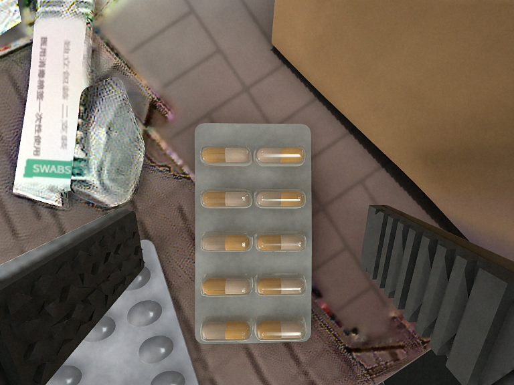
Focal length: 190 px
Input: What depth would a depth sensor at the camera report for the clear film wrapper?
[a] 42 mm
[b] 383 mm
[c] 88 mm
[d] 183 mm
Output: c
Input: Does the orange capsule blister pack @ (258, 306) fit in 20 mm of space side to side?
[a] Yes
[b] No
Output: b
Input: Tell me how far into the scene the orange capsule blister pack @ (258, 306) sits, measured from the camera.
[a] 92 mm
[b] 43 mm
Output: a
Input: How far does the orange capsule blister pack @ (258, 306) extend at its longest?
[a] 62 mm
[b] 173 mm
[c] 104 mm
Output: c
